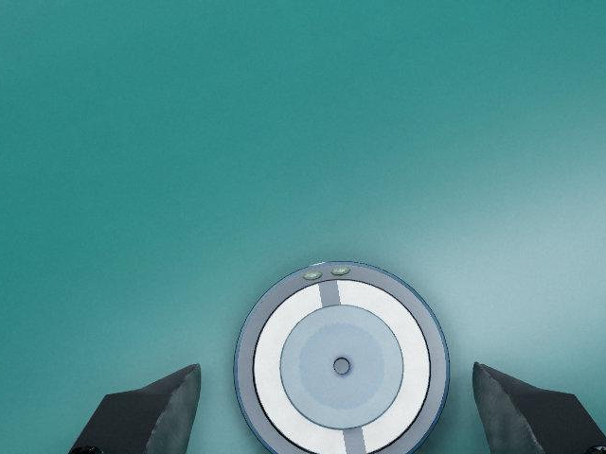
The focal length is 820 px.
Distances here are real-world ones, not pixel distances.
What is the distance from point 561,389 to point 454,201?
0.052m

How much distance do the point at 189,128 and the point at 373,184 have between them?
50mm

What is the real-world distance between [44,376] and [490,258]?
4.43 inches

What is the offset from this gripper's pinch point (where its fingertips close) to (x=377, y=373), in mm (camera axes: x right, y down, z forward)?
(9, 0, -2)

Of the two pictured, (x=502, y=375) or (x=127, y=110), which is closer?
(x=502, y=375)

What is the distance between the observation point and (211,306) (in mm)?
201

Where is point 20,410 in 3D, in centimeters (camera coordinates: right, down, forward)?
(-6.7, 4.4, 19.6)

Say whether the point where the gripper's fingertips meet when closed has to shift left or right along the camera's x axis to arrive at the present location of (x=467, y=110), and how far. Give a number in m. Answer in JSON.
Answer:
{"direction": "right", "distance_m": 0.035}

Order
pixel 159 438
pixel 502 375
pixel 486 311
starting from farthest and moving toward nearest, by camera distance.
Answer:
pixel 486 311
pixel 502 375
pixel 159 438

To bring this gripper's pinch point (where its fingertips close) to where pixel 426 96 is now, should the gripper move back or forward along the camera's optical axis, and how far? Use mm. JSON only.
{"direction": "forward", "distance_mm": 24}

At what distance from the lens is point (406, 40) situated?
0.215 metres

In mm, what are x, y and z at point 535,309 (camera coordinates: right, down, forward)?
(57, 20, 198)

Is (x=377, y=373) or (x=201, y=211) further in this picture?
(x=201, y=211)

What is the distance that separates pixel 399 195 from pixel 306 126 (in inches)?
1.18

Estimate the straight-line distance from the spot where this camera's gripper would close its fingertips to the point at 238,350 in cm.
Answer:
2.4

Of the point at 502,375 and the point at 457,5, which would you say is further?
the point at 457,5

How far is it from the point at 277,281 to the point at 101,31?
0.083 meters

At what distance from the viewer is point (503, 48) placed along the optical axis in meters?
0.214

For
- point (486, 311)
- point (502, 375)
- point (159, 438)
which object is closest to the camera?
point (159, 438)

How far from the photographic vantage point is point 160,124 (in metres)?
0.212

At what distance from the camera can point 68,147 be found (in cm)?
21.1

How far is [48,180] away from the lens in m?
0.210

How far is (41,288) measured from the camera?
0.667 feet

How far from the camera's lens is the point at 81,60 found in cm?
21.7

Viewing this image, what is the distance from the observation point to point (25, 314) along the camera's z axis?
202mm

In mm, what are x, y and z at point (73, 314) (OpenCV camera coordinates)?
(-56, 21, 201)

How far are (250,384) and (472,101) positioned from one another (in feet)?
0.301
